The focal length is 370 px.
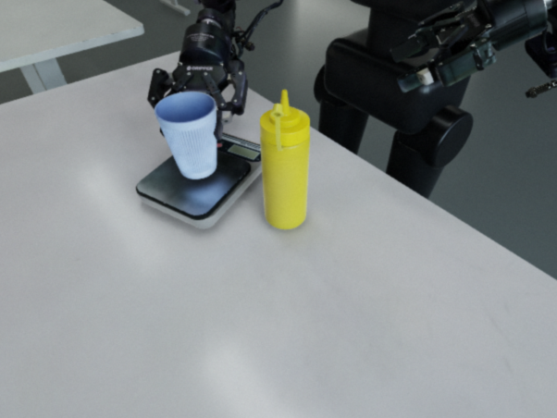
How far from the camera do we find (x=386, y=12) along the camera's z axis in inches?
25.76

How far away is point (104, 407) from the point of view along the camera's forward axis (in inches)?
14.80

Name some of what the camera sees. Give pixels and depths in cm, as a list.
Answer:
- blue cup (190, 129): 47.6 cm
- yellow squeeze bottle (289, 206): 50.7 cm

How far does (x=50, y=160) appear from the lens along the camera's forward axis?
26.52 inches

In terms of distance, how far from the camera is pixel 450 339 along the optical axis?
0.421 metres

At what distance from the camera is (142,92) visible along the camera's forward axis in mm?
854

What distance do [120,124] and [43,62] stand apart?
0.599 m

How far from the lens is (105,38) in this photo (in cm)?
112.2

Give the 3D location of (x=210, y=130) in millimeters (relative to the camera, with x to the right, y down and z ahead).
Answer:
(-93, -106, 500)

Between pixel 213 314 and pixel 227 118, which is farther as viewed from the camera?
pixel 227 118

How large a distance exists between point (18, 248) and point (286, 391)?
0.428 metres

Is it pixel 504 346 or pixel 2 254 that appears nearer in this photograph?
pixel 504 346

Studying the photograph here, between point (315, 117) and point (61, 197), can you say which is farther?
point (315, 117)

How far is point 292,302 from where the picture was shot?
45.7cm

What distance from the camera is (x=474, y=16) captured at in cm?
45.9

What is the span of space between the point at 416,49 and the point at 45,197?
620mm

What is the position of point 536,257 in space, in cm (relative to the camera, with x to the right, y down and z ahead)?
(97.7, 18.4, 141.9)

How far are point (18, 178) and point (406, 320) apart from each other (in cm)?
66.4
